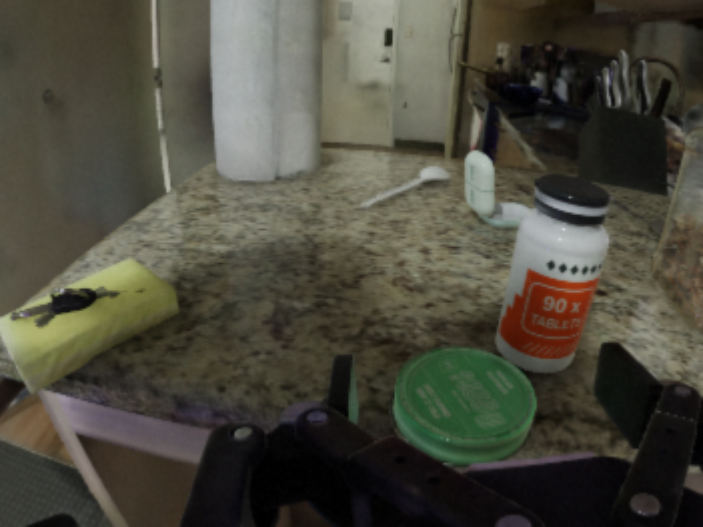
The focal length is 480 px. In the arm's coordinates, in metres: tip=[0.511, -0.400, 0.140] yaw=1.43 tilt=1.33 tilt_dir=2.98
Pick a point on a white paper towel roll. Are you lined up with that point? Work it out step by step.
White paper towel roll: at (263, 63)
Spot straight below the gripper: (451, 466)
Gap right in the image ≈ -0.160 m
Gap up in the image ≈ 0.393 m
Image right, in the arm's axes = (cos(yaw), sin(yaw)) = (cos(1.43), sin(1.43)) = (0.140, 0.990)
Image up, in the arm's axes = (-sin(yaw), cos(yaw)) = (-0.990, 0.140)
Move = gap right × image right + gap up × image up = -0.160 × (0.140, 0.990) + 0.393 × (-0.990, 0.140) = (-0.411, -0.103) m
Goal = tip + move = (0.511, -0.400) + (-0.411, -0.103) = (0.100, -0.503) m
Length of the move = √((-0.411)² + (-0.103)²) = 0.424 m
Lined up (within 0.02 m)? 0.424 ≥ 0.02, so no
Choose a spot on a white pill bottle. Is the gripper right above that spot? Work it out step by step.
White pill bottle: at (563, 297)
Spot straight below the gripper: (451, 466)
Gap right in the image ≈ 0.061 m
Gap up in the image ≈ 0.066 m
Image right, in the arm's axes = (cos(yaw), sin(yaw)) = (cos(1.43), sin(1.43)) = (0.140, 0.990)
Image up, in the arm's axes = (-sin(yaw), cos(yaw)) = (-0.990, 0.140)
Move = gap right × image right + gap up × image up = 0.061 × (0.140, 0.990) + 0.066 × (-0.990, 0.140) = (-0.057, 0.070) m
Goal = tip + move = (0.511, -0.400) + (-0.057, 0.070) = (0.454, -0.330) m
Length of the move = √((-0.057)² + 0.070²) = 0.090 m
Lined up (within 0.02 m)? 0.090 ≥ 0.02, so no
